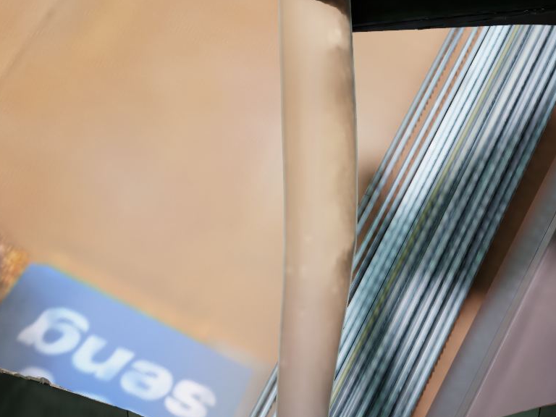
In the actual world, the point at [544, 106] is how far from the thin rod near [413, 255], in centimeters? A string stretched from the point at [544, 106] to the thin rod near [413, 255] would measure 8 cm.
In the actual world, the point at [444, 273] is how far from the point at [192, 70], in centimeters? A string stretched from the point at [444, 273] to the point at [192, 70] would measure 12 cm.
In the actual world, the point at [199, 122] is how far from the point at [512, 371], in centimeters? A string stretched from the point at [199, 122] to the point at [512, 371] would measure 14 cm.
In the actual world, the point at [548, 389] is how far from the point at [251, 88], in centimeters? A string stretched from the point at [548, 389] to the point at [251, 88] would measure 15 cm.
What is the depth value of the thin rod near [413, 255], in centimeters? The thin rod near [413, 255] sits 27 cm from the camera.
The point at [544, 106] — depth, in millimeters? Relative to the camera, the point at [544, 106] sits at a depth of 286 mm.
